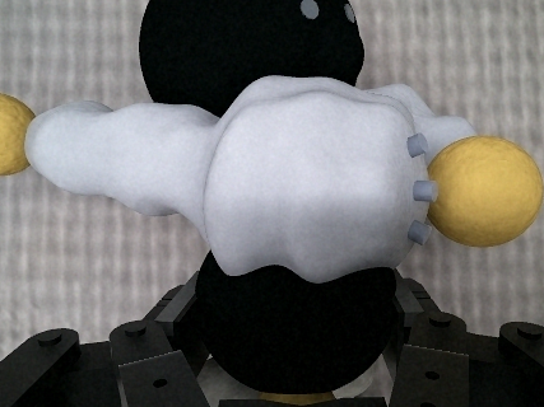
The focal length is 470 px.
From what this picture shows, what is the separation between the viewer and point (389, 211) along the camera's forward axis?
10.9 cm

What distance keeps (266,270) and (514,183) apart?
71 millimetres

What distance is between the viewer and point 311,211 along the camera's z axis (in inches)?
4.03

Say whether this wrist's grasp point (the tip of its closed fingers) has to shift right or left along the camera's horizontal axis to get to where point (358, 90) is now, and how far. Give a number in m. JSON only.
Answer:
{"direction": "right", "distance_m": 0.018}

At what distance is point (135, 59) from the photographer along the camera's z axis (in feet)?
0.664

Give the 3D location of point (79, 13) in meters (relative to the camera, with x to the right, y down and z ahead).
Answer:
(-0.084, -0.083, 0.205)

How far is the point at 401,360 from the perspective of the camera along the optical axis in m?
0.087

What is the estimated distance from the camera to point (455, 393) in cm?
7.7

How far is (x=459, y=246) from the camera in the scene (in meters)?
0.191

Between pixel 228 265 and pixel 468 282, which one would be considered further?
pixel 468 282

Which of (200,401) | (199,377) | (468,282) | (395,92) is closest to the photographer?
(200,401)

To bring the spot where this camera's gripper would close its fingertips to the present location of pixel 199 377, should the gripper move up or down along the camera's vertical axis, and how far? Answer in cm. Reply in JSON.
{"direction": "down", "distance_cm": 2.0}

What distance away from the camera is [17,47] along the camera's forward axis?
0.665ft

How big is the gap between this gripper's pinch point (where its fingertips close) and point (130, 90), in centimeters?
11.4

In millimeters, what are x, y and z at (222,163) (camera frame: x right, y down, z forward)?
(-11, -9, 108)

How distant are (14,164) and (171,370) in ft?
0.310

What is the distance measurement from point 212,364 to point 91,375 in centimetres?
4.1

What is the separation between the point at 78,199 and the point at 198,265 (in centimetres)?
5.7

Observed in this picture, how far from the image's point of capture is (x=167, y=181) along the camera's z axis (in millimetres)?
128

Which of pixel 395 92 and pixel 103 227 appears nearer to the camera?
pixel 395 92

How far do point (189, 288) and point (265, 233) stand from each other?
0.039m

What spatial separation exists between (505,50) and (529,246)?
83 mm

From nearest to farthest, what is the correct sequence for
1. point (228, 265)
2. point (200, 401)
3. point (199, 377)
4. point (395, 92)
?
point (200, 401) → point (228, 265) → point (199, 377) → point (395, 92)

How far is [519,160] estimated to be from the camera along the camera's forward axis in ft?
0.419

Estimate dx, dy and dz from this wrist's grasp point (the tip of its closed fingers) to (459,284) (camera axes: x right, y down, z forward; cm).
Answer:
(6.9, 0.2, 3.6)

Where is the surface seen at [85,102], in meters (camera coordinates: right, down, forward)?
(-0.057, -0.031, 0.144)

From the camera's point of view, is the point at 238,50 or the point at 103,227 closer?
the point at 238,50
